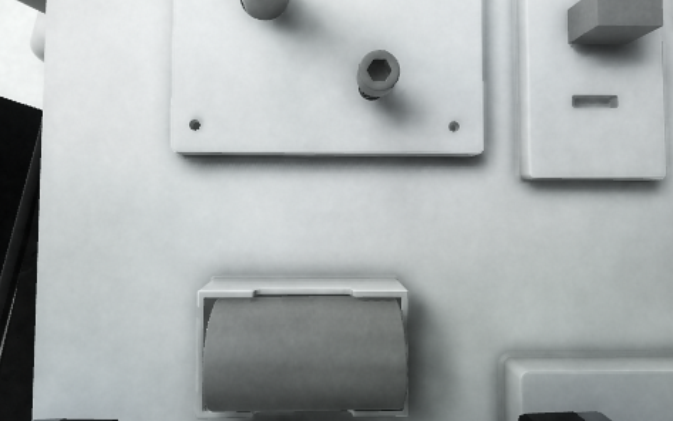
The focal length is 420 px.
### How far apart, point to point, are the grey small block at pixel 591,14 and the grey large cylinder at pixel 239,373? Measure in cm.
15.5

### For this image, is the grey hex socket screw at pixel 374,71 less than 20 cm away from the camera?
Yep.

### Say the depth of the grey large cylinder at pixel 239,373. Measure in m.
0.118

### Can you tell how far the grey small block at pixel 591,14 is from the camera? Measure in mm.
133

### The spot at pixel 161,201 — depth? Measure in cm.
14.8

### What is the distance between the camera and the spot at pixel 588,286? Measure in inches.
6.2

